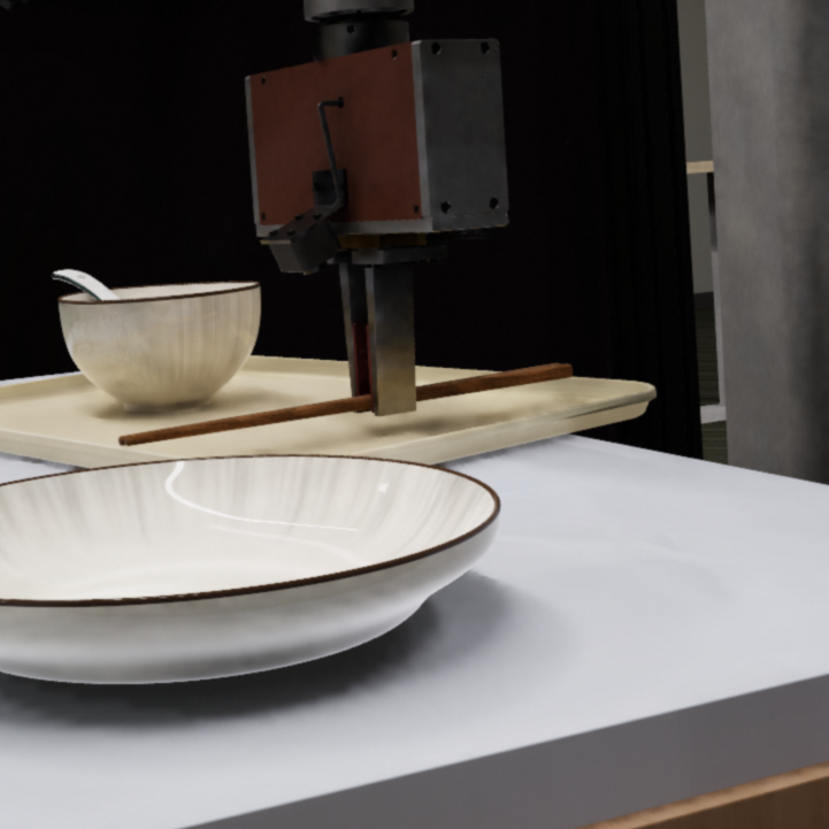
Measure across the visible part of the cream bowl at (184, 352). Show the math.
True size ≈ 10.4 cm
Edges: (70, 353), (254, 342)
Apparent size = √((254 − 70)² + (353 − 342)²) = 184 px
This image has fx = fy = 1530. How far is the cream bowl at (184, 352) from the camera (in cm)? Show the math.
Depth = focal length × true size / apparent size = 1530 × 10.4 / 184 = 86.5 cm
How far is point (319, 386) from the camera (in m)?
0.926
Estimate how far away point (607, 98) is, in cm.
202.6
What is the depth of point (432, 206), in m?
0.661
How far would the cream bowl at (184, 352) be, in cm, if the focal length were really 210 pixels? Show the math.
Depth = focal length × true size / apparent size = 210 × 10.4 / 184 = 11.9 cm
